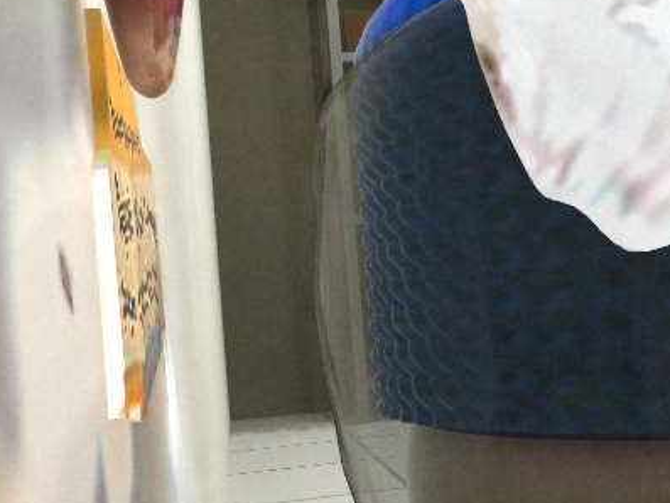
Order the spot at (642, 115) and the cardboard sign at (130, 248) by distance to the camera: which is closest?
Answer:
spot at (642, 115)
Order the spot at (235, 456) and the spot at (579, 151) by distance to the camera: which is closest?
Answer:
spot at (579, 151)
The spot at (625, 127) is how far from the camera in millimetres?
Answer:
141
